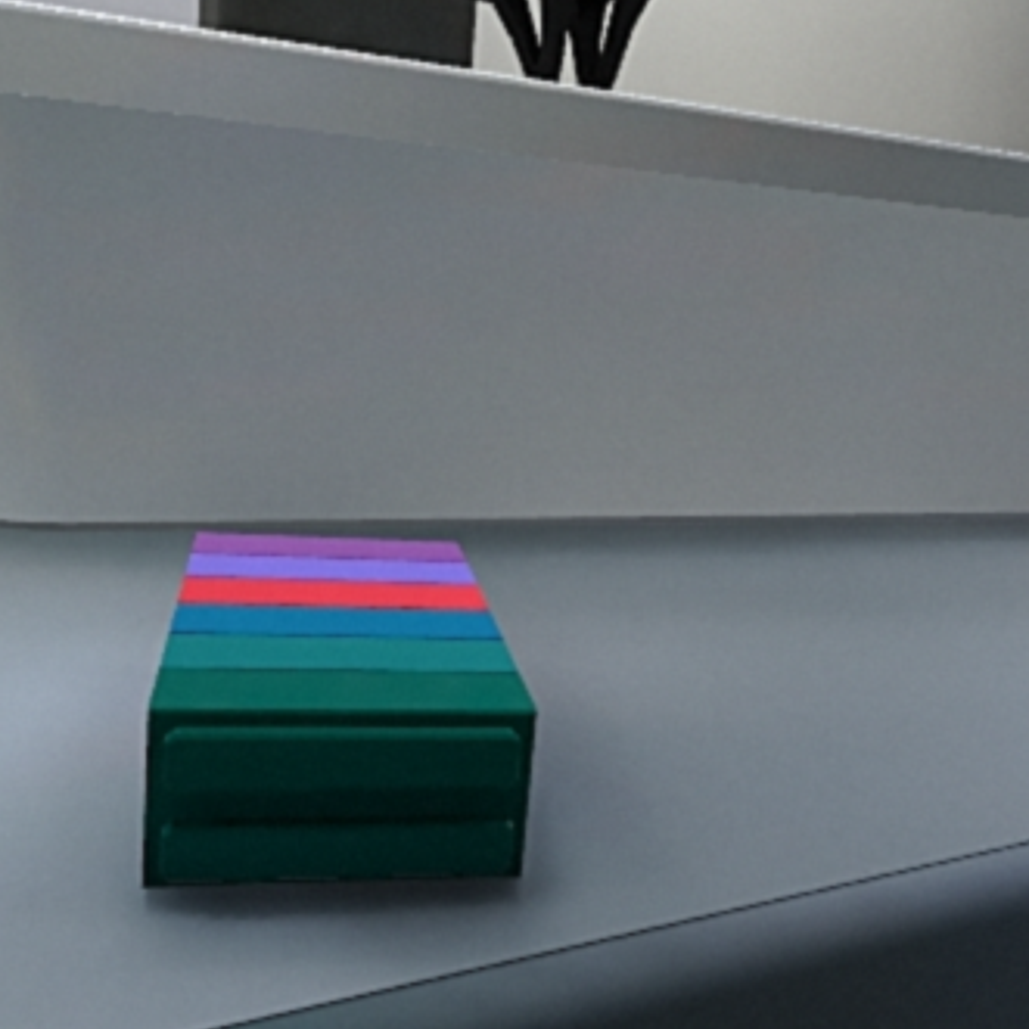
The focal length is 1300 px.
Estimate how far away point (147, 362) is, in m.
0.209
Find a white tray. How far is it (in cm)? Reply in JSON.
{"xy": [262, 340], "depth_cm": 21.6}
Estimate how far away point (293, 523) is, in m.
0.229
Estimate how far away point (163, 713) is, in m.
0.104
